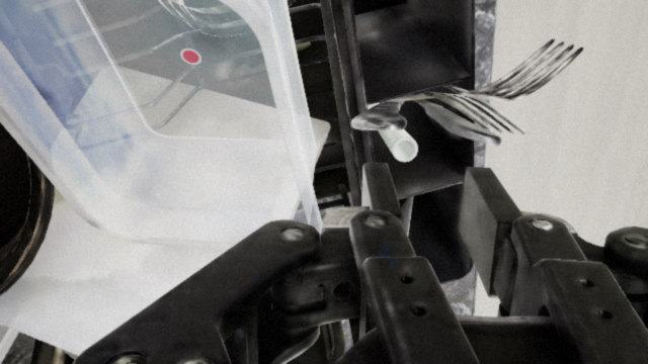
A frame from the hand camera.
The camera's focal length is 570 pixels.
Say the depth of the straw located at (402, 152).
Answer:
22.8 centimeters
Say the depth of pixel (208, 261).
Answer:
33.1 centimeters
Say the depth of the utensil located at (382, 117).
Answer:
21.2 centimeters
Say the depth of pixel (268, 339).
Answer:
12.3 centimeters
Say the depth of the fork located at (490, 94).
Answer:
27.4 centimeters
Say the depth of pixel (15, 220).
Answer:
33.8 centimeters
